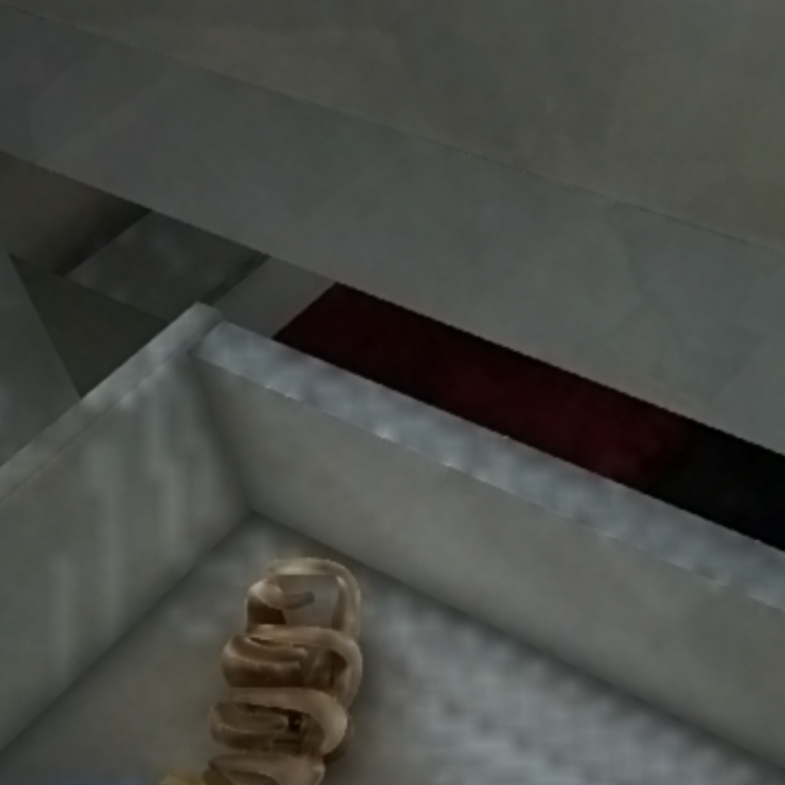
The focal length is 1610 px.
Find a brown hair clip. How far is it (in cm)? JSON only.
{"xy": [285, 740], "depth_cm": 43.8}
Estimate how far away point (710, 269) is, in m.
0.32
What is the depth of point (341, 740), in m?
0.44
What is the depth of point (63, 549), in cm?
45.4
